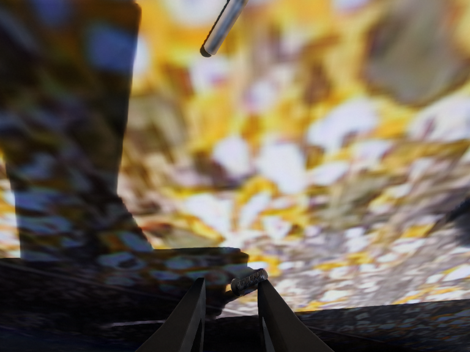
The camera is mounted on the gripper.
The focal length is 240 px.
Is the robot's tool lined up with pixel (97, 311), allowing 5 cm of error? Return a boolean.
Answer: False
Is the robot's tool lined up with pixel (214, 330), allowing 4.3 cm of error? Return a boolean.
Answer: False
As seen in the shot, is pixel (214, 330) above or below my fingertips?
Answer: Below.
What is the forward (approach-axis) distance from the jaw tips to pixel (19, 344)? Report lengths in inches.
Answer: 1.4 in.
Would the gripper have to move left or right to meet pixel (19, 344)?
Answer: Left.
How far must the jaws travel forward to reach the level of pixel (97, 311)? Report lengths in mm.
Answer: 13 mm.
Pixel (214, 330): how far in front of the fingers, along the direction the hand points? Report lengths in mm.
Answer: 30 mm.
